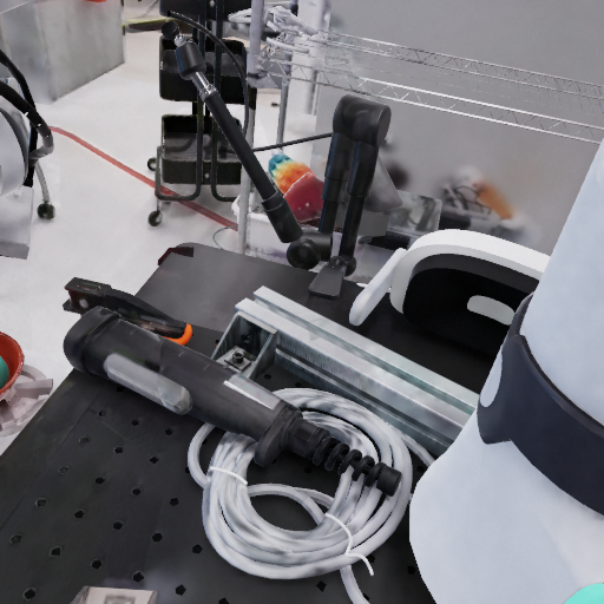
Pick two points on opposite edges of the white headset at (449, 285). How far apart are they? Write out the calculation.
True size: about 9.7 cm
Endpoints: (438, 334), (462, 230)
Size in the image = sqrt((462 - 438)^2 + (334 - 230)^2) = 107 px
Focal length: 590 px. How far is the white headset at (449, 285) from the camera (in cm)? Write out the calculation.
Depth = focal length * true size / size in the image = 590 * 9.7 / 107 = 53.5 cm
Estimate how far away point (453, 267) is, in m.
0.50
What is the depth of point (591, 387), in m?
0.20
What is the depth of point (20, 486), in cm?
38.2
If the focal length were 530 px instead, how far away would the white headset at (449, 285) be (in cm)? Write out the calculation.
Depth = focal length * true size / size in the image = 530 * 9.7 / 107 = 48.0 cm
